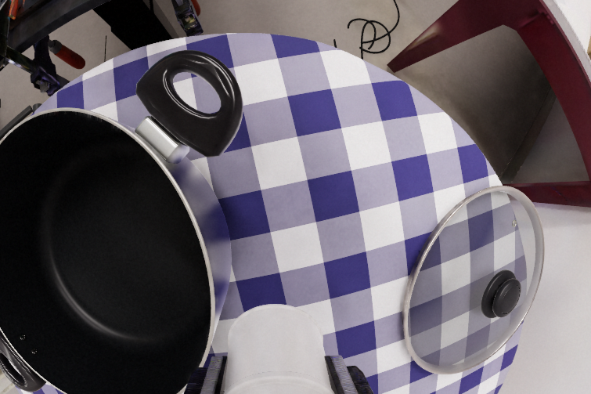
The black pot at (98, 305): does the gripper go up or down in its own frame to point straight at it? down
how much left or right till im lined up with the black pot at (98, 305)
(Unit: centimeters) left by 19.6
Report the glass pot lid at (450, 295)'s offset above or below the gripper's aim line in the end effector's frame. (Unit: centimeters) down by 4.2
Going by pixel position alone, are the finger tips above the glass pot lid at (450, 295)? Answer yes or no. no
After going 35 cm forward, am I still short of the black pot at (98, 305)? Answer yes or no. no
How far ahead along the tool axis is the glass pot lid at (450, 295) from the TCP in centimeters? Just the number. 12.9
